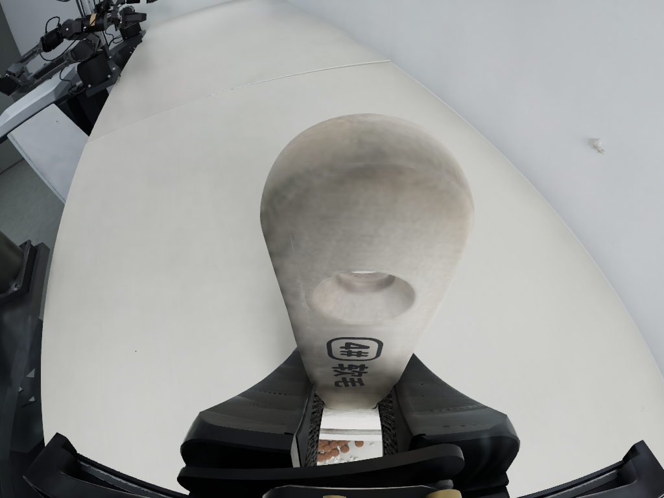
What distance is the paint brush at x=391, y=179 from the camera at? Report lengths in cm. Answer: 2.7 centimetres
What distance is the spot at pixel x=561, y=217 from the camera at? Report lengths in cm. Answer: 35.7 centimetres
What distance is the spot at pixel x=478, y=127 from the camera at? Report lengths in cm. Answer: 46.4 centimetres
